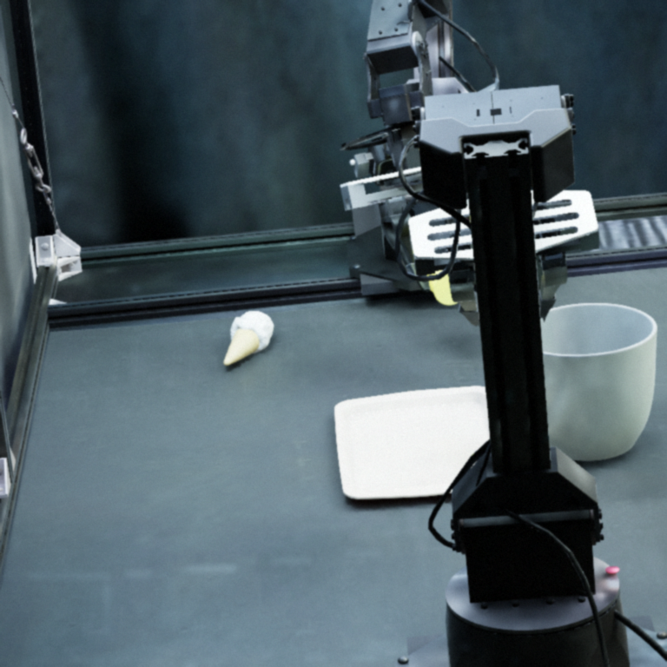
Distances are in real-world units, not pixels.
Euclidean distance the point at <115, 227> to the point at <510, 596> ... 3.8 feet
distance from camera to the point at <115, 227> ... 9.2 feet
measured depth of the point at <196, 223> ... 9.3 feet
